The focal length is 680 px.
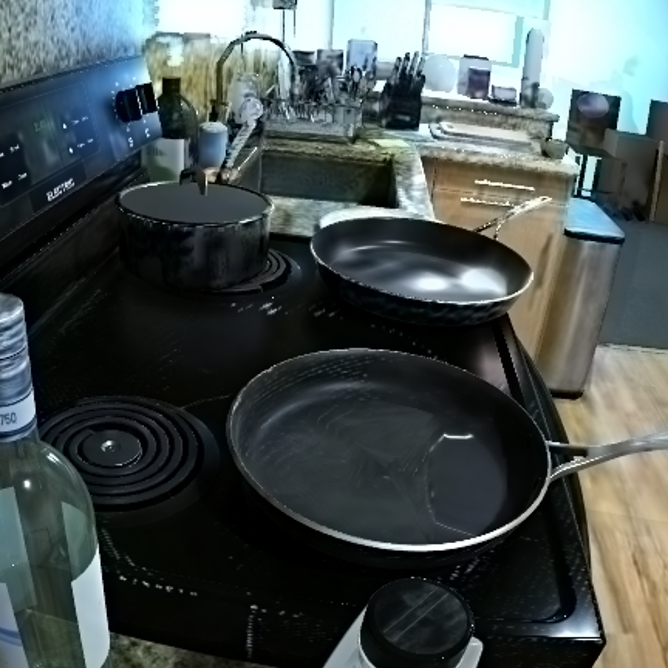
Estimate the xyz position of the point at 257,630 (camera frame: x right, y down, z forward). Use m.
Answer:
(-0.048, 0.210, 0.450)

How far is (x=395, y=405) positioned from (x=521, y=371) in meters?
0.19

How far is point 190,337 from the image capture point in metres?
0.78

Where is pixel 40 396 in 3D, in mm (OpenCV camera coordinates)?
(-288, 66, 631)

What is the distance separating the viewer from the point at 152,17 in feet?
3.88

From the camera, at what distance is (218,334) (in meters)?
0.79

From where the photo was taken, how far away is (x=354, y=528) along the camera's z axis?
515 mm

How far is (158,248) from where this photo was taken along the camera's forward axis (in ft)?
2.72

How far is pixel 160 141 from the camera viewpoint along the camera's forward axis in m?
1.22

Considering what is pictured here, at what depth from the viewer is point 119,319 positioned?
79.6 cm

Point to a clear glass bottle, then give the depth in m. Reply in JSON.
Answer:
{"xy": [20, 504], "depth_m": 0.278}

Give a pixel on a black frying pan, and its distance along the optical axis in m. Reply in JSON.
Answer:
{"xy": [416, 288], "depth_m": 0.942}

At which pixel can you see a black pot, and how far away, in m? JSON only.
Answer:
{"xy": [181, 251], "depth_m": 0.828}

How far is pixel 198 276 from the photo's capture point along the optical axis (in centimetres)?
84.7
